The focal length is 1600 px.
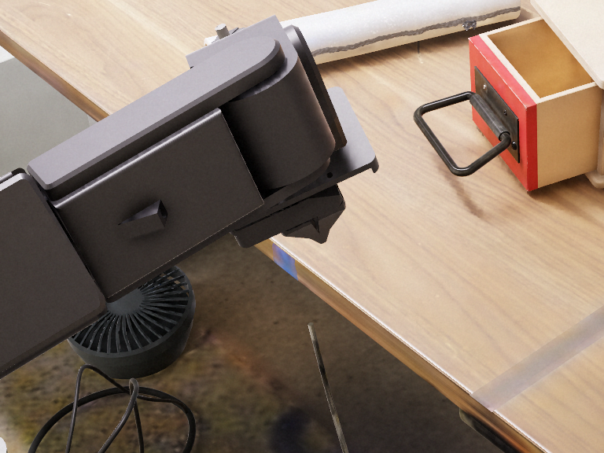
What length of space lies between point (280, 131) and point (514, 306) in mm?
450

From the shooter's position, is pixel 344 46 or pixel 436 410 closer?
pixel 344 46

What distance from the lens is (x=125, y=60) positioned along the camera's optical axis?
5.115ft

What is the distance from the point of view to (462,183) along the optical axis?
1375 millimetres

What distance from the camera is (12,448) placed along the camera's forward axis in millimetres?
2359

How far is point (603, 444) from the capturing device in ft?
3.728

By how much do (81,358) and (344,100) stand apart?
59.77 inches

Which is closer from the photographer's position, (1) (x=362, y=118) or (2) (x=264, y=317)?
(1) (x=362, y=118)

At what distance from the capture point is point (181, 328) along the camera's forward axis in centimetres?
242.5

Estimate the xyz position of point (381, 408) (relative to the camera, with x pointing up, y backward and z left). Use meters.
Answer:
(-0.269, -2.372, -0.117)

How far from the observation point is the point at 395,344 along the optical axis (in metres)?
1.243

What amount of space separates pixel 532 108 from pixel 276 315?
1.288 m

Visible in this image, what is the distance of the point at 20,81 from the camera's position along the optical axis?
268.0 centimetres

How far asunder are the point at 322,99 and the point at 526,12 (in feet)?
2.277

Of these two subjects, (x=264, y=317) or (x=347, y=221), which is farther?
(x=264, y=317)

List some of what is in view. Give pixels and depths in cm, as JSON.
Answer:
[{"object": "red fronted wooden drawer", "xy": [546, 119], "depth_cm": 131.0}]

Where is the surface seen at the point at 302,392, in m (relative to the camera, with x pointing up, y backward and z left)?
(-0.249, -2.409, -0.001)

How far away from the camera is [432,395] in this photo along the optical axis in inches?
93.88
